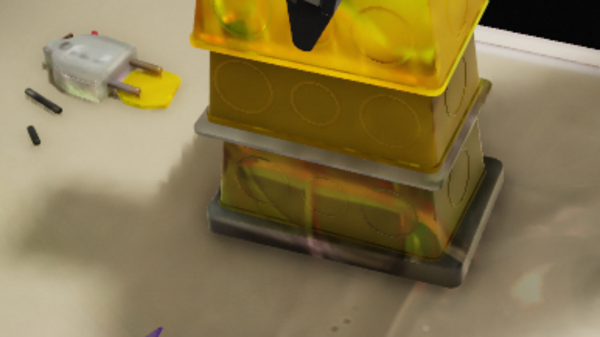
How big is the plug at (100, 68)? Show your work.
Actual span ≈ 7.1 cm
Opposite edges: (43, 49), (175, 93)
Apparent span = √((175 - 43)² + (93 - 49)²) = 139 px
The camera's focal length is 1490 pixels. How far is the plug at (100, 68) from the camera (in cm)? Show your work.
Depth = focal length × actual span / apparent span = 1490 × 7.1 / 139 = 76.1 cm
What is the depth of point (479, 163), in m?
0.649
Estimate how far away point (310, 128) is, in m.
0.596
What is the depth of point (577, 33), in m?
1.054
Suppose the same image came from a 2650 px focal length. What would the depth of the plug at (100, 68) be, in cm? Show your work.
Depth = focal length × actual span / apparent span = 2650 × 7.1 / 139 = 135.4 cm
